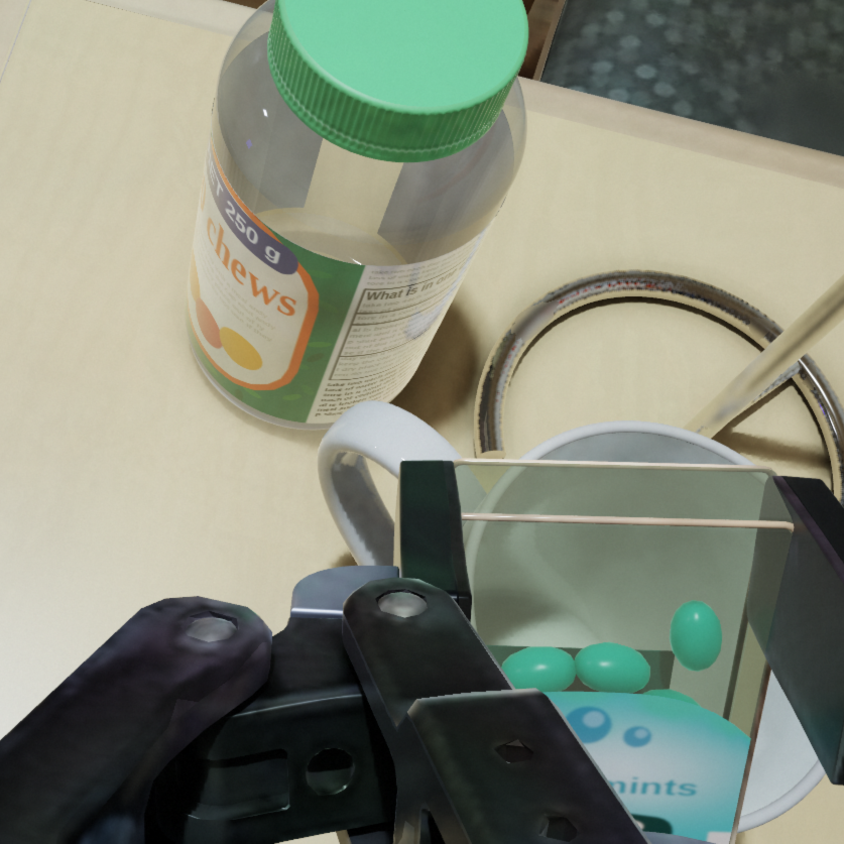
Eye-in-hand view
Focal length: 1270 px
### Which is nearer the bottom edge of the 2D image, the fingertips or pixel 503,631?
Pixel 503,631

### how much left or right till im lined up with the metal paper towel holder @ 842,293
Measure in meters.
Right 0.081 m

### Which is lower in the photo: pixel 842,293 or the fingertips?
The fingertips

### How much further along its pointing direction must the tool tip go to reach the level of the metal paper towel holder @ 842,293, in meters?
0.144 m

